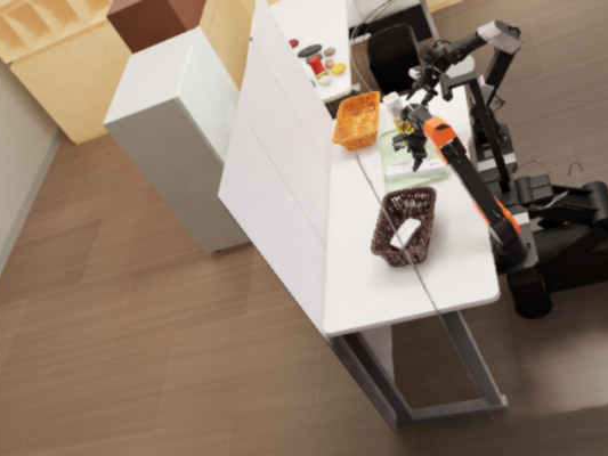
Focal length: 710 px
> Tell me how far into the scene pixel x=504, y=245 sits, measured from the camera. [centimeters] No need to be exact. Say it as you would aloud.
two hundred thirty-six centimetres
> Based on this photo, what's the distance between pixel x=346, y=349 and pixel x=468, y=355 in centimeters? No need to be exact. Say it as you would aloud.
forty-three centimetres
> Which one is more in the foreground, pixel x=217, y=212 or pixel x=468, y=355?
pixel x=468, y=355
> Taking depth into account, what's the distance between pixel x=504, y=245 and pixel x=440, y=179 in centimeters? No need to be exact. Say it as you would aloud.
forty-four centimetres
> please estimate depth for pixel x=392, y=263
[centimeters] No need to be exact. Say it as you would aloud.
two hundred forty-nine centimetres
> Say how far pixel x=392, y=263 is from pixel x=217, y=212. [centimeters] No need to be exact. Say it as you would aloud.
one hundred sixty-four centimetres
